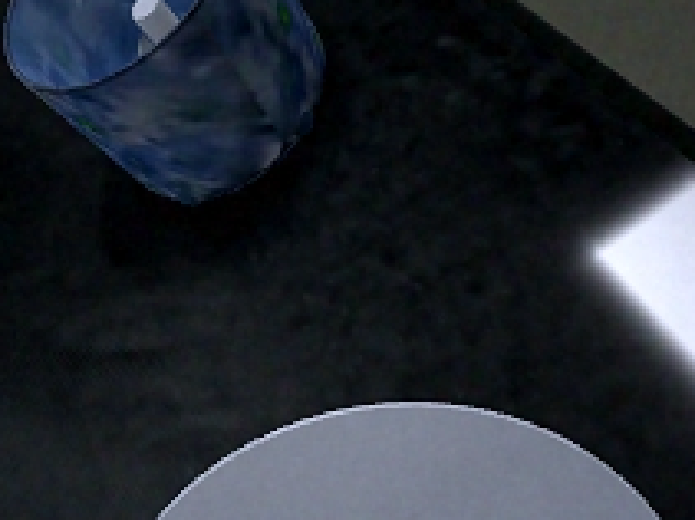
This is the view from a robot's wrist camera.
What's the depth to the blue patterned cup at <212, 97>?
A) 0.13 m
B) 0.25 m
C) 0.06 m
B
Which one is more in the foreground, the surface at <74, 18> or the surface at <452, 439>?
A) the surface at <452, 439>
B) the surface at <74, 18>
A
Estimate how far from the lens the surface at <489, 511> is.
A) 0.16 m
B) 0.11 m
B
